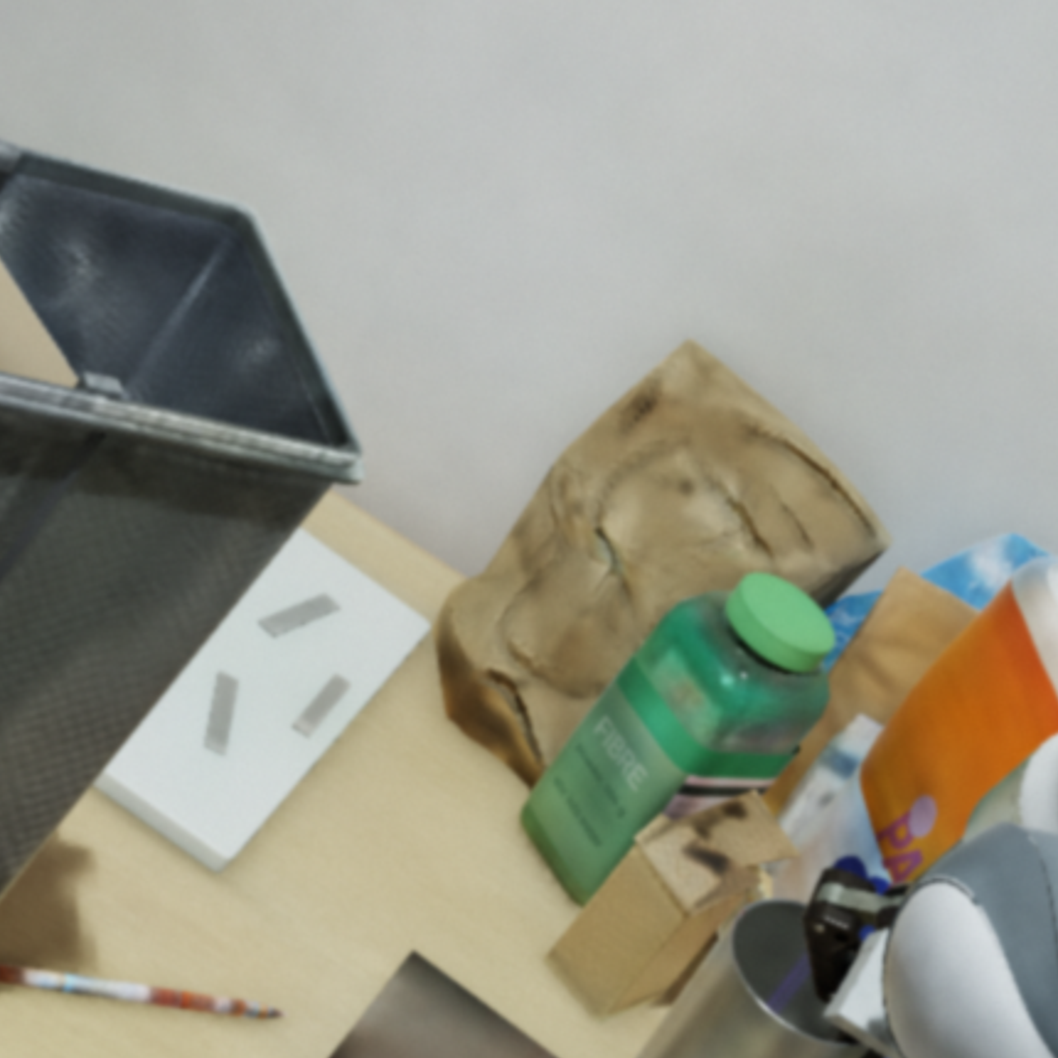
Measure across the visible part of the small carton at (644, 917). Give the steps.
Real size ≈ 14.0 cm
Edge pixels: (566, 988), (767, 809)
Apparent size = √((767 − 566)² + (988 − 809)²) = 269 px
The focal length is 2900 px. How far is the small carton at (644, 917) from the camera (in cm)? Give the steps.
Distance from the camera = focal length × real size / apparent size = 2900 × 14.0 / 269 = 150.9 cm
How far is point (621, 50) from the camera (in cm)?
161.3
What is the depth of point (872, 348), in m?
1.682
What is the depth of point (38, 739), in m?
1.098
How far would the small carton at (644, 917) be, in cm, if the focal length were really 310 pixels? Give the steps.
Distance from the camera = focal length × real size / apparent size = 310 × 14.0 / 269 = 16.1 cm
